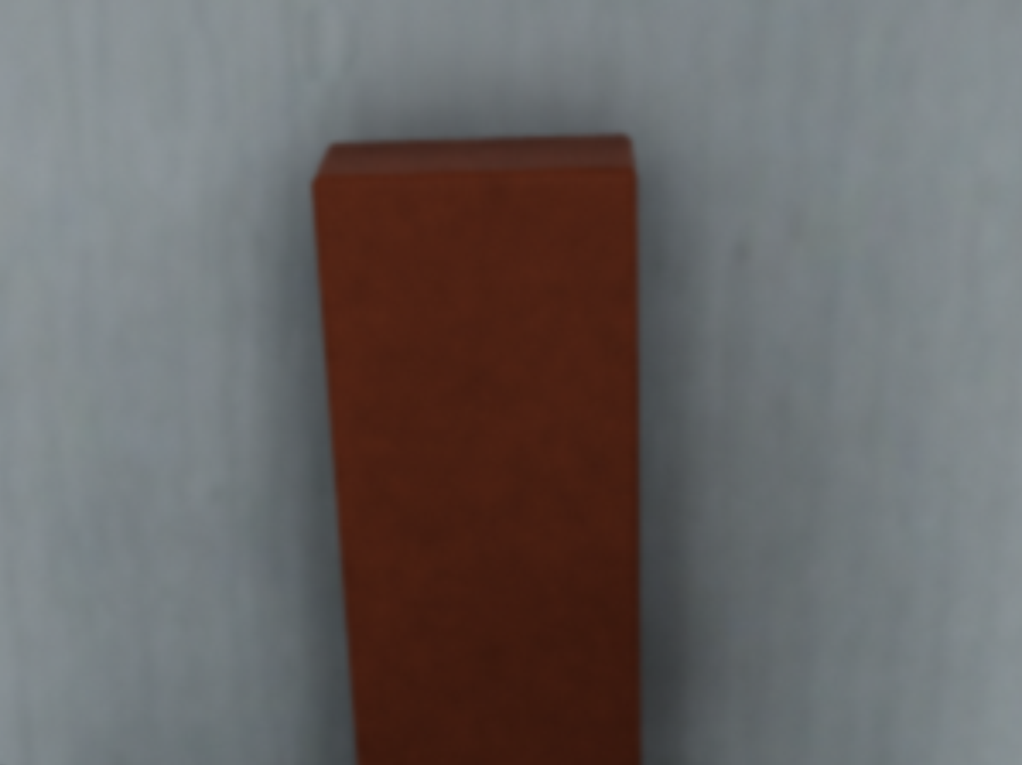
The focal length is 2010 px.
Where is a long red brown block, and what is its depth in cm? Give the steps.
Location: (476, 251)
Opposite edges: (342, 573), (638, 566)
Size in the image = √((638 − 342)² + (573 − 566)²) = 296 px
Actual size ≈ 2.9 cm
Depth = focal length × actual size / size in the image = 2010 × 2.9 / 296 = 19.7 cm
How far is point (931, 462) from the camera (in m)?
0.20
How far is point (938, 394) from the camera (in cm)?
20.1
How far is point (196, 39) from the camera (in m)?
0.19
